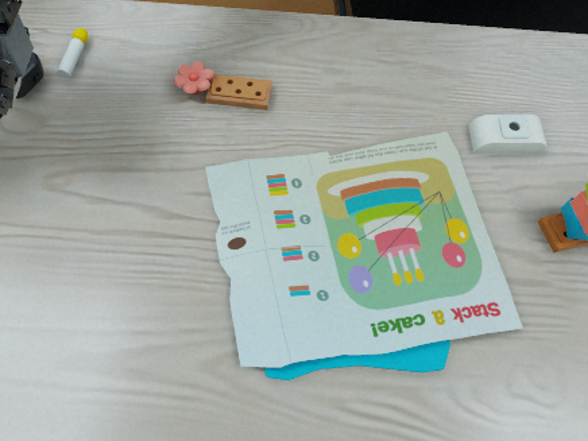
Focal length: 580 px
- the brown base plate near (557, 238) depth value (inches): 21.4
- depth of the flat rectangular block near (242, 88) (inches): 23.3
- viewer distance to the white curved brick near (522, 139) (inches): 22.7
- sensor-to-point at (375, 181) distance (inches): 22.1
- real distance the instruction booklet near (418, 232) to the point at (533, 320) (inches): 4.5
